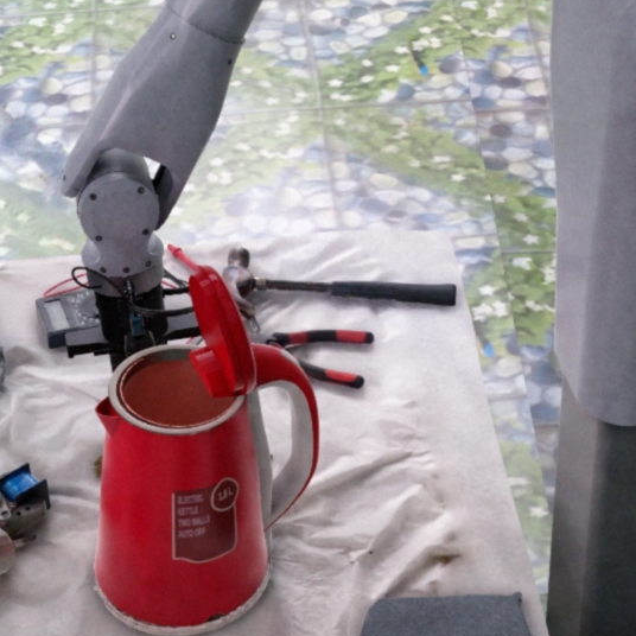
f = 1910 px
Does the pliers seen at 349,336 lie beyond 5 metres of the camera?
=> No.
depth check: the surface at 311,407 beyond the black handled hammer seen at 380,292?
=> No.
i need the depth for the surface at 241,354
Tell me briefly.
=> Roughly 1.63 metres.
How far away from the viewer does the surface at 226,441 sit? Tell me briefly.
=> Looks like 1.68 metres.
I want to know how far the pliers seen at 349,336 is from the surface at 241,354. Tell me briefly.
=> Just about 0.47 metres.
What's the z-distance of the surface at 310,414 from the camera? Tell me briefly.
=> Depth: 1.77 metres.
